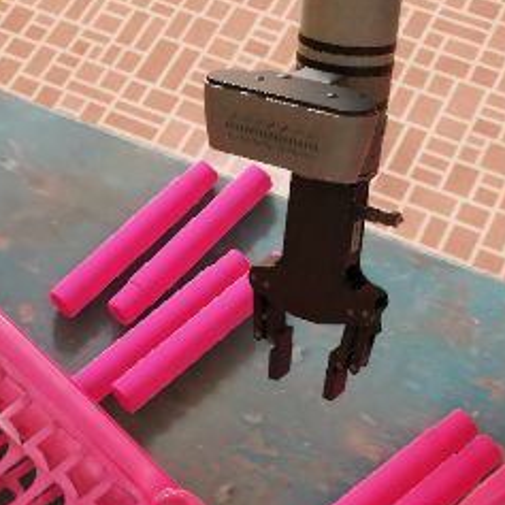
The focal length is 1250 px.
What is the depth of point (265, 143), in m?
0.659
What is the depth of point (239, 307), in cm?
93.9
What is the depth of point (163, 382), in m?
0.916
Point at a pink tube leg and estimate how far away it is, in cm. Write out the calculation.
Position in the image: (94, 265)
Edge pixels: (57, 308), (211, 166)
Size in pixels = √((211 - 57)² + (308 - 166)²) = 209 px
Actual size ≈ 16.8 cm
Distance = focal length × actual size / size in pixels = 1250 × 16.8 / 209 = 100.5 cm
